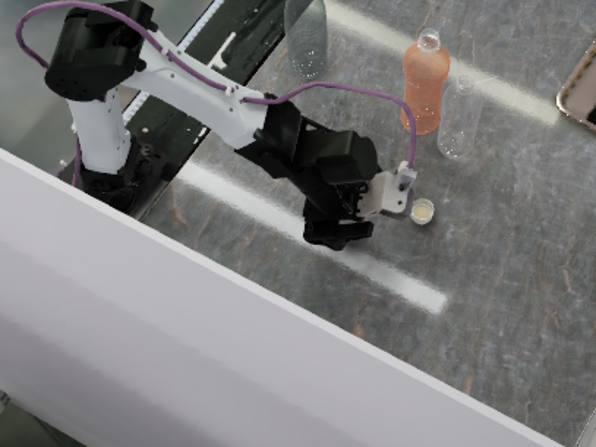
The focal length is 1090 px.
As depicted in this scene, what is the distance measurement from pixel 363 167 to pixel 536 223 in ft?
1.214

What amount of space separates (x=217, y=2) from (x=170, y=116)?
0.760 feet

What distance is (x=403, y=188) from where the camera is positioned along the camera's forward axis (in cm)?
142.4

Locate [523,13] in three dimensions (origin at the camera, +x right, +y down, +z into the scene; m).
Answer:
(0.369, -0.343, 1.770)

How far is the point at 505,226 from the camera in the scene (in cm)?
160.1

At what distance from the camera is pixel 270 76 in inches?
68.21

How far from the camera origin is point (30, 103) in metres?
1.726

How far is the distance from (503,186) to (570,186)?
0.102 m

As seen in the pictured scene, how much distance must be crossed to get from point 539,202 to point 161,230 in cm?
56.5

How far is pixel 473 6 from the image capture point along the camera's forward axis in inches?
70.09

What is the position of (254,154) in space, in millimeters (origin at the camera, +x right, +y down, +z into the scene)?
(-54, -85, 1349)

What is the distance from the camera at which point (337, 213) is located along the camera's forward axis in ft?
4.792

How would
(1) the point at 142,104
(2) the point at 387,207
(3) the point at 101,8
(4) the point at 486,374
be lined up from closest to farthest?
(3) the point at 101,8 → (2) the point at 387,207 → (4) the point at 486,374 → (1) the point at 142,104

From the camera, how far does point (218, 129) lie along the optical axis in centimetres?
132.3

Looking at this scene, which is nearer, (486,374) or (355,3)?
(486,374)

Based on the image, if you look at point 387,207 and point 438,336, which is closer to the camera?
point 387,207

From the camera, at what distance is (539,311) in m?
1.539
